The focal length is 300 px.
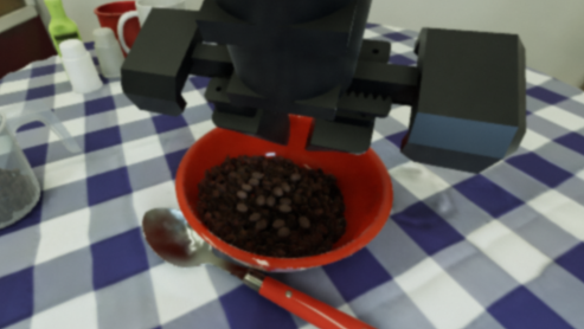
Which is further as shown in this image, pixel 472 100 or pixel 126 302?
pixel 126 302

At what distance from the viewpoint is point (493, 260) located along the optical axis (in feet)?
0.858

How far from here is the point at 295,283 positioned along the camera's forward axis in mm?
226

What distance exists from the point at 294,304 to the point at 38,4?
1.128m

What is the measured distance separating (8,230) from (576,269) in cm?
45.9

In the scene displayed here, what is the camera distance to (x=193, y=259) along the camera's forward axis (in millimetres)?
226

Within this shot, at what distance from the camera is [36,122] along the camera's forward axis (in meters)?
0.337

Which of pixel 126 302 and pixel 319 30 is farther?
pixel 126 302

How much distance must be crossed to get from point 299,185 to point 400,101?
0.141 meters

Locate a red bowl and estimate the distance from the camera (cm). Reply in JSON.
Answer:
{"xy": [359, 191], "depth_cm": 26.0}

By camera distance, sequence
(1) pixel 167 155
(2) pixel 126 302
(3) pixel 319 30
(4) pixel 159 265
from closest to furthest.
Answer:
(3) pixel 319 30 → (2) pixel 126 302 → (4) pixel 159 265 → (1) pixel 167 155

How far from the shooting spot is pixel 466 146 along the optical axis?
0.423 feet

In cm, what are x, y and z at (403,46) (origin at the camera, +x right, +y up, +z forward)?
(19.5, 22.2, 59.2)

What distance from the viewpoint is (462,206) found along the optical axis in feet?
0.988

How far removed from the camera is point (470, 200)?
0.308m

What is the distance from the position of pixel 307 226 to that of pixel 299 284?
1.67 inches

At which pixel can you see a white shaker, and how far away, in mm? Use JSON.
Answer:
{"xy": [76, 63], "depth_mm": 369}

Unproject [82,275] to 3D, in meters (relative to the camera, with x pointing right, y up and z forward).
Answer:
(-0.164, -0.086, 0.206)

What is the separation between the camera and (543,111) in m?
0.440

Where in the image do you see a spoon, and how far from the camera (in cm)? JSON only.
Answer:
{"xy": [169, 238], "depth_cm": 22.9}
